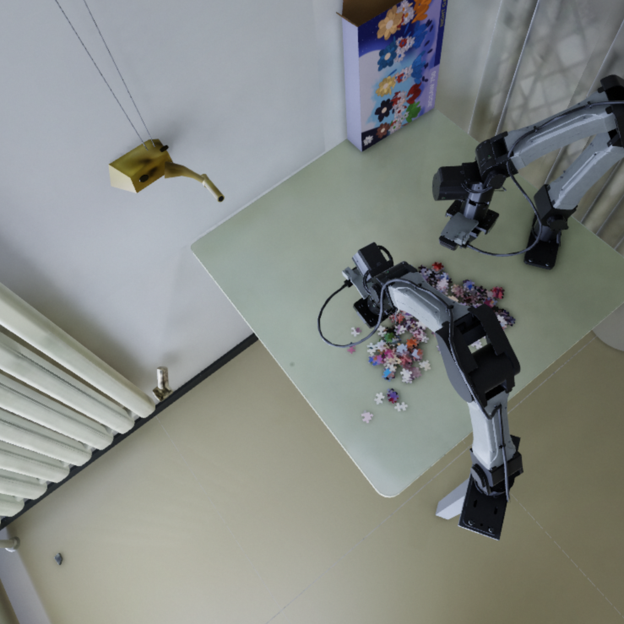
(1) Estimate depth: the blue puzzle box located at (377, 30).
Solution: It's roughly 3.9 ft from the lens.
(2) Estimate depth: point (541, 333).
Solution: It's roughly 4.0 ft from the lens.
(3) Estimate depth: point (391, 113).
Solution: It's roughly 4.7 ft from the lens.
